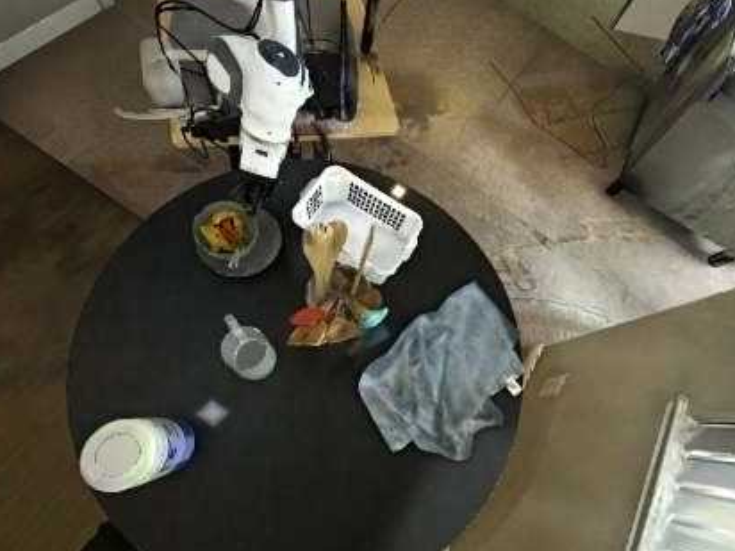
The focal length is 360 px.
camera to the blue cloth at pixel (420, 393) distance pls
Measure in centimeters. Round it.
Along the camera's viewing axis, the blue cloth at pixel (420, 393) is 85 cm out.

From the camera, how far is the wooden spoon at pixel (339, 243)? Measure in centimeters. Round it.
The wooden spoon at pixel (339, 243) appears at a camera distance of 74 cm.

distance from camera to the white blue canister at pixel (102, 459)? Measure in centimeters. Round it.
In this image, the depth of the white blue canister at pixel (102, 459) is roughly 55 cm.

camera to the dark gray bowl at pixel (250, 232) distance pls
Measure in centimeters. Round it.
The distance between the lens and the dark gray bowl at pixel (250, 232) is 88 cm.

I need to know: is the clear mug at pixel (252, 346) over 40 cm from the camera? (yes/no)
yes

How far does the wooden spoon at pixel (339, 243) sit from the white blue canister at pixel (102, 459)? Measure in centimeters. Round it.
The segment joining the white blue canister at pixel (102, 459) and the wooden spoon at pixel (339, 243) has a length of 53 cm.

what depth is the surface at (338, 104) at
Measure in centimeters. Round it.
The z-distance from the camera to the surface at (338, 104) is 114 cm.

What's nearer the camera in this picture, the surface at (72, 464) or the surface at (418, 172)?
Comparing the surface at (72, 464) with the surface at (418, 172), the nearer to the camera is the surface at (72, 464).

